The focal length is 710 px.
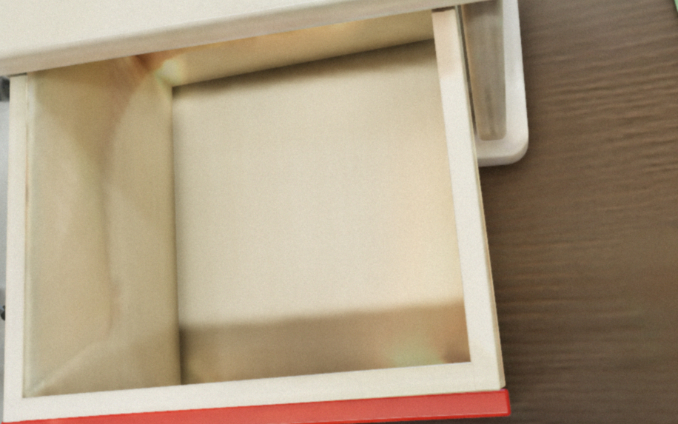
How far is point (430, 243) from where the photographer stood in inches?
9.14

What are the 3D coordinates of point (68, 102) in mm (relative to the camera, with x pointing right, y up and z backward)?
(-75, 31, -197)

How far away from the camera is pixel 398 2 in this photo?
15.2cm

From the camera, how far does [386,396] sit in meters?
0.142

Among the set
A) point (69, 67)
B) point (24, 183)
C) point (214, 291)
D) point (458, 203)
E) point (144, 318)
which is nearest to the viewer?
point (458, 203)

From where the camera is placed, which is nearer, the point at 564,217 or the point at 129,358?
the point at 129,358

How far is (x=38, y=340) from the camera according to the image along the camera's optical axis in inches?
6.68

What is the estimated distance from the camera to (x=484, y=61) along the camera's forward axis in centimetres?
19.1

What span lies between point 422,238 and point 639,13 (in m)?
0.110

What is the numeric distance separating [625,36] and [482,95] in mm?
75

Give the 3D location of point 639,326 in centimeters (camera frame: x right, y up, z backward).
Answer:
(9.2, -3.5, -22.1)

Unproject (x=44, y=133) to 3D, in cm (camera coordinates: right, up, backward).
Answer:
(-7.7, 2.0, -18.4)

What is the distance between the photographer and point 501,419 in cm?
22.2

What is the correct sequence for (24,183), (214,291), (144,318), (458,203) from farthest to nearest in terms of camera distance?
(214,291) → (144,318) → (24,183) → (458,203)

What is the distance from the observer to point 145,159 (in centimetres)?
23.8

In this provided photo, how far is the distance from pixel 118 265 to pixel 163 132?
6.2 cm

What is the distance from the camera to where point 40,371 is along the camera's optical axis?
0.169 metres

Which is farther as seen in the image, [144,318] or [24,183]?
[144,318]

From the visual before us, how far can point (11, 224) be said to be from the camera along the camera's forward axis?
0.563 ft

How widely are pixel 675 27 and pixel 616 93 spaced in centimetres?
3.0

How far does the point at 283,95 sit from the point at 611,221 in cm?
11.9

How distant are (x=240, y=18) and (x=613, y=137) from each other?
0.142 metres
